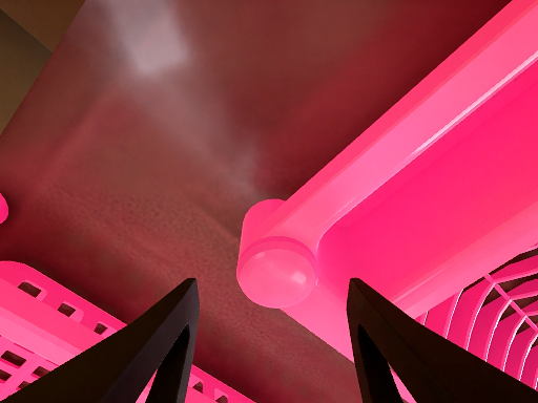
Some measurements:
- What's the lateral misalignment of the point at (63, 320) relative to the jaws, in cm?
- 9.7 centimetres to the left.
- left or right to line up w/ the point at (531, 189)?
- Right.
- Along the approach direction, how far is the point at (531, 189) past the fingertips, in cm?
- 2.0 centimetres.
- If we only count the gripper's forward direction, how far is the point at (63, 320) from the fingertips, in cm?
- 2.7 centimetres.
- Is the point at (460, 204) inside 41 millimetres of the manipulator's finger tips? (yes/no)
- No.
